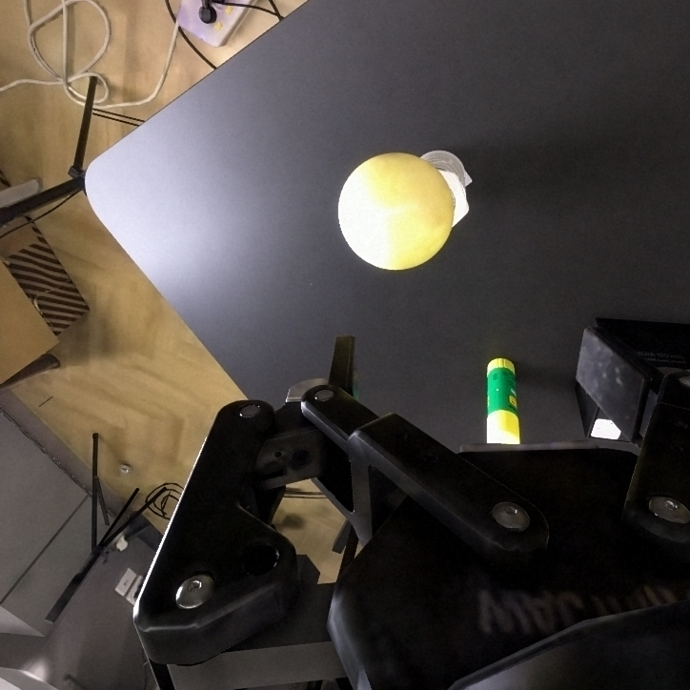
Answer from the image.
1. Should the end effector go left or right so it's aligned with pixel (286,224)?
left
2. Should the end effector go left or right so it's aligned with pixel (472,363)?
right
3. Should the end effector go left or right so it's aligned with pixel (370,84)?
left
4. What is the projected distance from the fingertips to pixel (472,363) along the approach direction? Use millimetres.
319 mm
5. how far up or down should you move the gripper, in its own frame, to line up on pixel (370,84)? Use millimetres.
111 mm up
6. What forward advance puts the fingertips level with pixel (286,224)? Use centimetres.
33.2 cm
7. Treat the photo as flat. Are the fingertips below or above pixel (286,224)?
below
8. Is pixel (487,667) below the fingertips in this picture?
yes
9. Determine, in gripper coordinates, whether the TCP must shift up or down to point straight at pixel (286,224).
down
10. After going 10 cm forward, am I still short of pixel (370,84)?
yes
